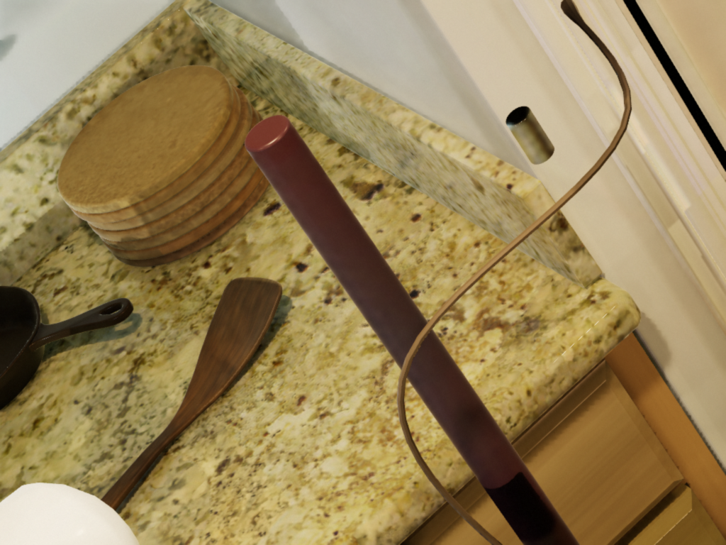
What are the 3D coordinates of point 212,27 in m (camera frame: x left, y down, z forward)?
(0.134, -0.219, 2.409)

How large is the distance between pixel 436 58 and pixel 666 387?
33.0 centimetres

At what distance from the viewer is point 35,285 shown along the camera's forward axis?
2.441 meters

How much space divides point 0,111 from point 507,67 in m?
0.669

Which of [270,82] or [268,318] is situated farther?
[270,82]

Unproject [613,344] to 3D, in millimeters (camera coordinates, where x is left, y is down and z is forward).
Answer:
(-185, 53, 1992)

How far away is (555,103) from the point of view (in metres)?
1.942

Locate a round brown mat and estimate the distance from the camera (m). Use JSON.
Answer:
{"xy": [155, 213], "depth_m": 2.310}

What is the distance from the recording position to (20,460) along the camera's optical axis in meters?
2.244

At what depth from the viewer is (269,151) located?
1373mm

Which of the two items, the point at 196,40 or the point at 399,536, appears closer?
the point at 399,536

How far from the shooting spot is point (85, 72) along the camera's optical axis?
96.66 inches

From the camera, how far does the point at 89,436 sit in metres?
2.216

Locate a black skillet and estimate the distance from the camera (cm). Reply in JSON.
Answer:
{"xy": [18, 318], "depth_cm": 239.5}

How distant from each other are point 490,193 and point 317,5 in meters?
0.228

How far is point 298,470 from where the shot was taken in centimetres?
203.4

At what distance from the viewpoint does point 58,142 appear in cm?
243.7

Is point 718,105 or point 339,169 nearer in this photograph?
point 718,105

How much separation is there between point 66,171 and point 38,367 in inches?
7.15

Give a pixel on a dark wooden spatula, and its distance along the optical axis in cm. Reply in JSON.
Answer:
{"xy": [259, 295], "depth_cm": 218.5}
